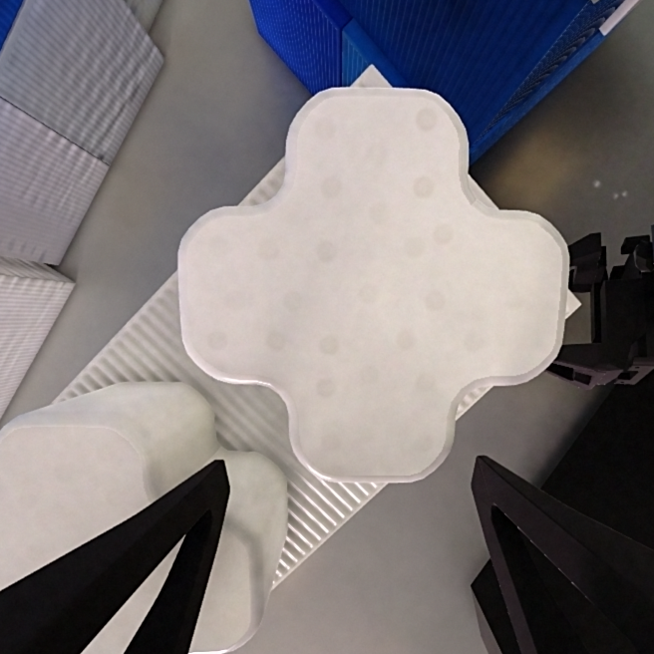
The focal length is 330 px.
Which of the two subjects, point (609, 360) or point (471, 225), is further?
point (609, 360)

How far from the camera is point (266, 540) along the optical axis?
0.402 feet

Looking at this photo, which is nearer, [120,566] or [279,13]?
[120,566]

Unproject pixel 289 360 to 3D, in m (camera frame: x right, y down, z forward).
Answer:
(-0.011, 0.013, 0.111)

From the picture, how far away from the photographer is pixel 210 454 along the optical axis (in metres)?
0.154

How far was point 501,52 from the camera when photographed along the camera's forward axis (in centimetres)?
21.0

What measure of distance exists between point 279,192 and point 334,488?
13.7cm

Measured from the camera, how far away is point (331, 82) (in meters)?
0.390

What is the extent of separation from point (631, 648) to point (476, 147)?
0.460 metres

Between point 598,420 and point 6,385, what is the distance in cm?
79.7

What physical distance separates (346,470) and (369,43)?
1.149 ft

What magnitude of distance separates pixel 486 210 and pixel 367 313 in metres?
0.050

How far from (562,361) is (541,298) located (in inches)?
6.82

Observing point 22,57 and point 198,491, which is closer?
point 198,491

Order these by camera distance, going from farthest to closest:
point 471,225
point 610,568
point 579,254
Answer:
point 579,254
point 471,225
point 610,568

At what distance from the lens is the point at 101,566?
0.183 ft

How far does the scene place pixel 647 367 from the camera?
0.207 m

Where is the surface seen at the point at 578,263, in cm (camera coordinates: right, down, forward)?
(20.9, -4.8, 26.0)

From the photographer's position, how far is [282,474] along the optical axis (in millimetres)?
162

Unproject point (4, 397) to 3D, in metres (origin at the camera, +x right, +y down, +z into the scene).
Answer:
(-0.436, 0.106, 0.480)

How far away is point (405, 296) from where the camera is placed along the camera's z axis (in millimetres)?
108

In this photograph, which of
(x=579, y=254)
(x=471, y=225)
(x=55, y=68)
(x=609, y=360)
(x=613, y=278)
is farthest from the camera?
(x=55, y=68)

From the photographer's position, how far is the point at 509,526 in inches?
3.34
